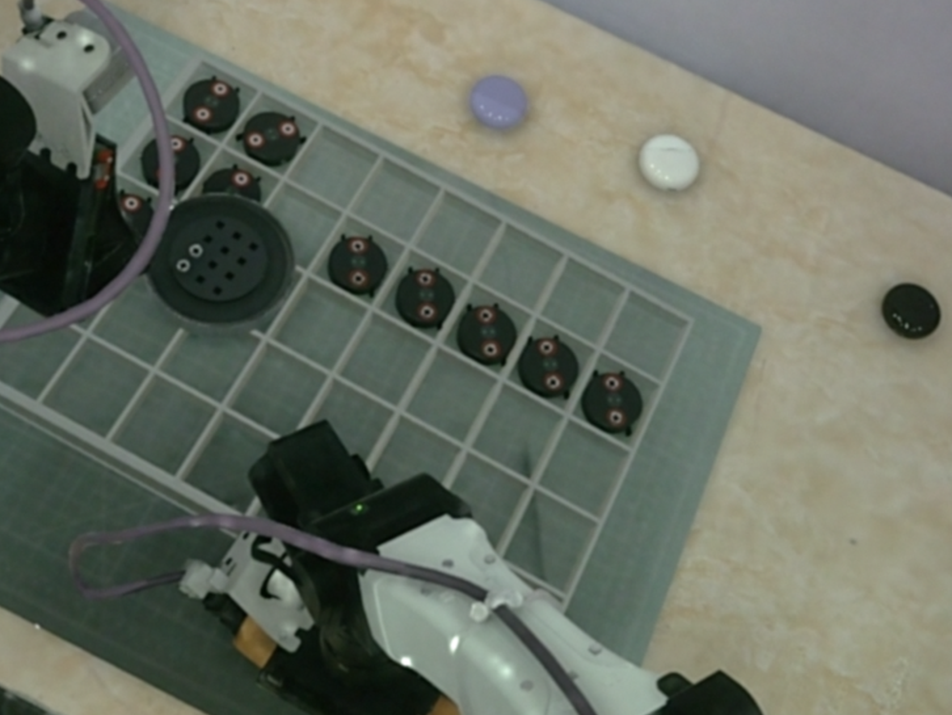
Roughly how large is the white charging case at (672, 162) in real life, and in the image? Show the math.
Real size ≈ 5.0 cm
Edge pixels: (639, 162), (698, 162)
Size in pixels = 698 - 639 = 59 px
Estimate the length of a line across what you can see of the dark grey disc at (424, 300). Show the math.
Real size ≈ 4.7 cm
Edge pixels: (422, 328), (427, 269)
Size in pixels = √((427 - 422)² + (328 - 269)²) = 59 px
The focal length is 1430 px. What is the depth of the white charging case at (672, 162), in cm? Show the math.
Distance from the camera = focal length × real size / size in pixels = 1430 × 5.0 / 59 = 121.2 cm
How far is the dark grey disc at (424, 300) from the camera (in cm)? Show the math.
Distance from the camera = focal length × real size / size in pixels = 1430 × 4.7 / 59 = 113.9 cm
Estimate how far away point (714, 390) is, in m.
1.110
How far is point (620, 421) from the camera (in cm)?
106.7
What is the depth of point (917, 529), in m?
1.090
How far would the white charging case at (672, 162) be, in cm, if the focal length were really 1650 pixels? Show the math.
Distance from the camera = focal length × real size / size in pixels = 1650 × 5.0 / 59 = 139.8 cm
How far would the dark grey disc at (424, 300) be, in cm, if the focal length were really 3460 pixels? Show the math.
Distance from the camera = focal length × real size / size in pixels = 3460 × 4.7 / 59 = 275.6 cm
